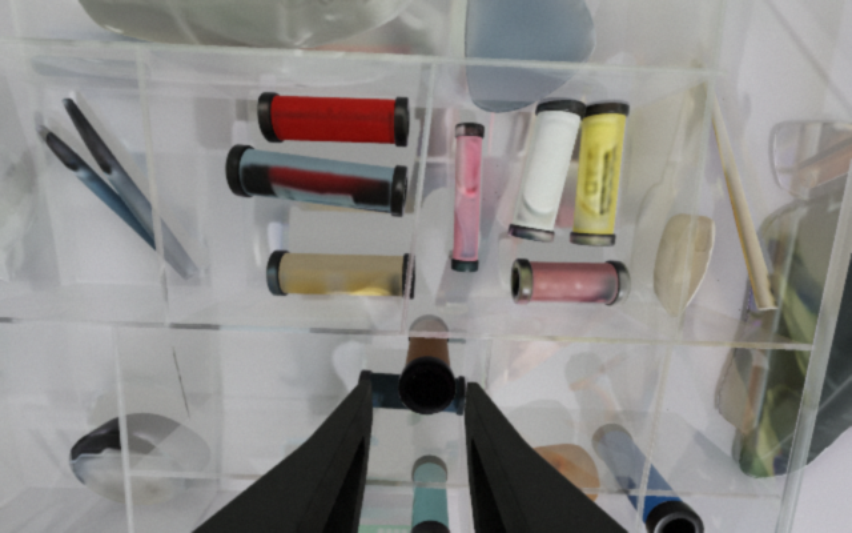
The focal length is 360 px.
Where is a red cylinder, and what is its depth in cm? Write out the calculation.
Pixel: (289, 123)
Opposite edges: (257, 116), (409, 121)
Size in pixels = sqrt((409 - 257)^2 + (121 - 116)^2) = 152 px
True size ≈ 5.7 cm
Distance from the camera = focal length * true size / size in pixels = 360 * 5.7 / 152 = 13.5 cm
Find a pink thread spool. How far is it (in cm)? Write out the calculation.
Pixel: (574, 275)
Opposite edges: (568, 302), (569, 262)
Size in pixels = sqrt((569 - 568)^2 + (302 - 262)^2) = 40 px
True size ≈ 1.6 cm
Distance from the camera = focal length * true size / size in pixels = 360 * 1.6 / 40 = 14.4 cm
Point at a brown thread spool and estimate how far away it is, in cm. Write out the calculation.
Pixel: (431, 391)
Opposite edges: (399, 375), (454, 375)
Size in pixels = 454 - 399 = 55 px
True size ≈ 1.7 cm
Distance from the camera = focal length * true size / size in pixels = 360 * 1.7 / 55 = 11.1 cm
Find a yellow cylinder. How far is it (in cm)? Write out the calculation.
Pixel: (599, 163)
Opposite edges: (591, 246), (607, 102)
Size in pixels = sqrt((607 - 591)^2 + (246 - 102)^2) = 145 px
True size ≈ 5.4 cm
Distance from the camera = focal length * true size / size in pixels = 360 * 5.4 / 145 = 13.4 cm
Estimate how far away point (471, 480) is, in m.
0.093
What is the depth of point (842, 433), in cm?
17.1
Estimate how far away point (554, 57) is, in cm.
13.3
